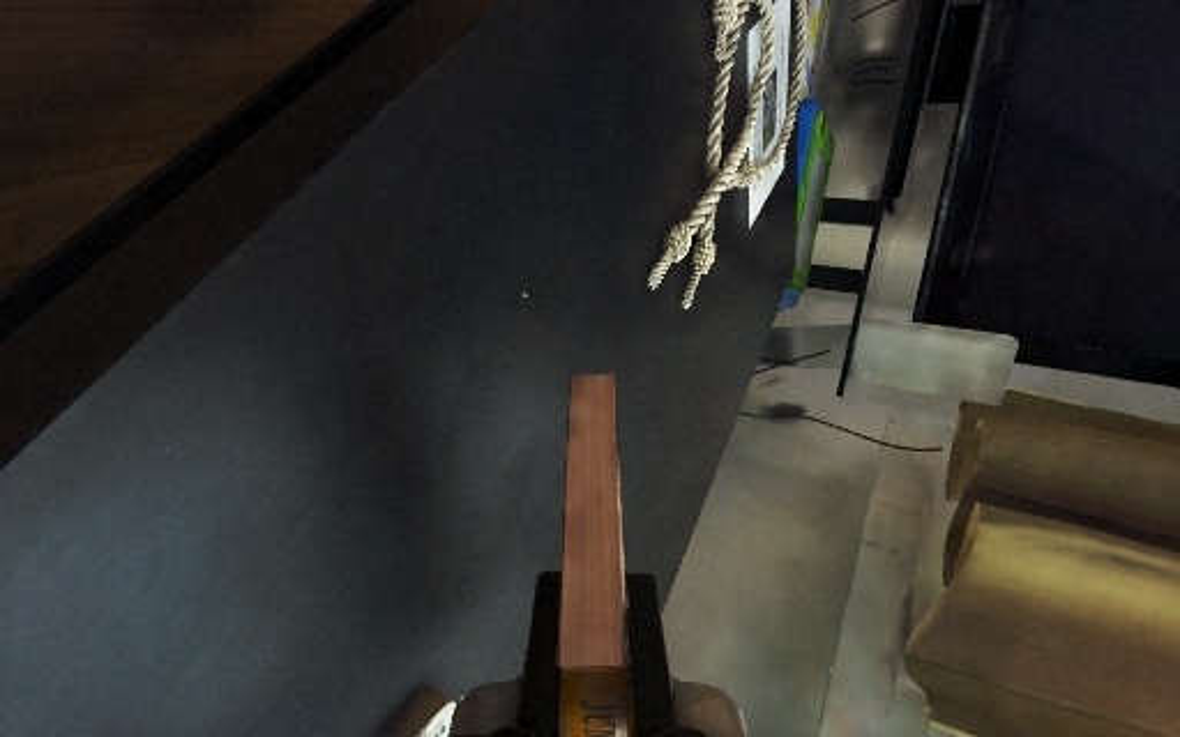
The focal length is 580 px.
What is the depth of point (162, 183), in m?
0.333
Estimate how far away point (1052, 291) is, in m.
0.938
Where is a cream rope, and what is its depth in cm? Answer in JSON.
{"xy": [715, 173], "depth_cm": 43.1}
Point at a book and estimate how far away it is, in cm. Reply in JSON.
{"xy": [593, 420], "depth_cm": 17.3}
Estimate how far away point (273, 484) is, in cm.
17.6
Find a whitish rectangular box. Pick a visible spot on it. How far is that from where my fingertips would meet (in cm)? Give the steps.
Where the fingertips would meet: at (595, 602), depth ≈ 13.5 cm
Whitish rectangular box: at (976, 362), depth ≈ 85.8 cm
Ahead = object depth - fingertip depth = 85.8 - 13.5 = 72.3 cm
Right of the fingertips ≈ 57.1 cm
Down from the fingertips ≈ -6.3 cm
Total distance = sqrt(ahead^2 + right^2 + down^2) = sqrt(72.3^2 + 57.1^2 + (-6.3)^2) = 92.3 cm
